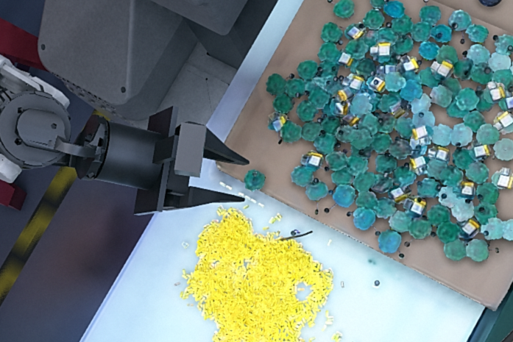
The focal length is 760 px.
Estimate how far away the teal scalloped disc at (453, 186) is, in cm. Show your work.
True size ≈ 4.1 cm
Edges: (437, 189), (473, 183)
Size in the image = √((473 - 437)² + (189 - 183)²) = 36 px
Depth = focal length × true size / size in the image = 760 × 4.1 / 36 = 86.6 cm
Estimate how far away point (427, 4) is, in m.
0.897
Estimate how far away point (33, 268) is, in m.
1.710
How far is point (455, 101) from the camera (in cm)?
86.7
